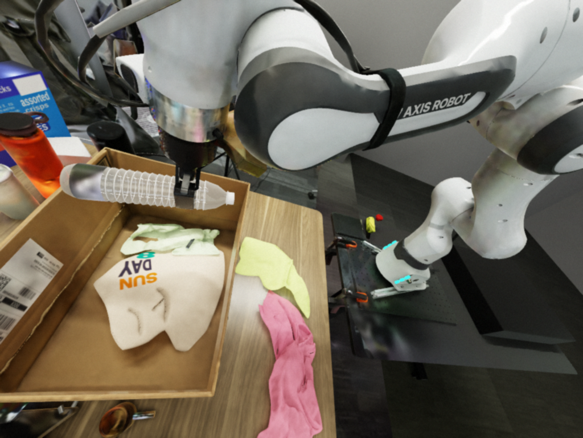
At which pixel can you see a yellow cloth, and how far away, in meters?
[258,263], 0.706 meters

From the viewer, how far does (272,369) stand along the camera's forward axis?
1.717 feet

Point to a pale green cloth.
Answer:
(167,232)

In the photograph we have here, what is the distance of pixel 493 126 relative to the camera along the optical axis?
0.32m

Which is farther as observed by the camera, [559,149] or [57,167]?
[57,167]

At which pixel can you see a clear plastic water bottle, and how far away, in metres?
(140,186), 0.343 metres

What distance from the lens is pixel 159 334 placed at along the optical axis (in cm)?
49.8

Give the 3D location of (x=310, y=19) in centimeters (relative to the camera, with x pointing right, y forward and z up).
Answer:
(1.6, 17.2, 17.2)

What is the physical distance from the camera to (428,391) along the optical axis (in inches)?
52.03

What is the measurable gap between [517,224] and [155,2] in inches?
27.66

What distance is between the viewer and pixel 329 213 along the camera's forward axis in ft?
6.84

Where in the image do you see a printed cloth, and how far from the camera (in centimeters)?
(136, 316), 45.3 centimeters

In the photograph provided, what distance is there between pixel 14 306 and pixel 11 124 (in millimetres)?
420

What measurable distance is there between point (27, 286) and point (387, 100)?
61.2cm

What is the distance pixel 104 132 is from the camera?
647mm

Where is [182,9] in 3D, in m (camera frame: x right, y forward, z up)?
(-0.078, 0.142, 0.149)

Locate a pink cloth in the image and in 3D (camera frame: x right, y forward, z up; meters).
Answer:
(297, 425), at (0.014, 0.479, -0.496)

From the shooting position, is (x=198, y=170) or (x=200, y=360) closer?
(x=198, y=170)

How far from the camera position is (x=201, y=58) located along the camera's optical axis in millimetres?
168

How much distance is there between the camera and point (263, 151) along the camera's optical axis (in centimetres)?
16.2

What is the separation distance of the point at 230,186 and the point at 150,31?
16.97 inches

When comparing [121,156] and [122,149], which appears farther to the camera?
[122,149]
